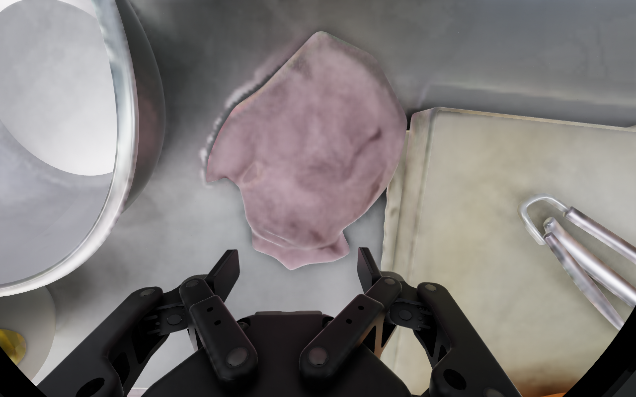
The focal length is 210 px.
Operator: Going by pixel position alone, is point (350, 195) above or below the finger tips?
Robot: In the photo, point (350, 195) is above the finger tips.
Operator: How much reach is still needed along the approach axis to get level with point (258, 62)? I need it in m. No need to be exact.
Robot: About 0.02 m along the axis.
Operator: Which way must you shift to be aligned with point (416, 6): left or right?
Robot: Right for point (416, 6).
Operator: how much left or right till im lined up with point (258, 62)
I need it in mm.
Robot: 28 mm to the left to line up with point (258, 62).
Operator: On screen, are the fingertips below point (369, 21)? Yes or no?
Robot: Yes.
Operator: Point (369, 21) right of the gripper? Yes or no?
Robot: yes
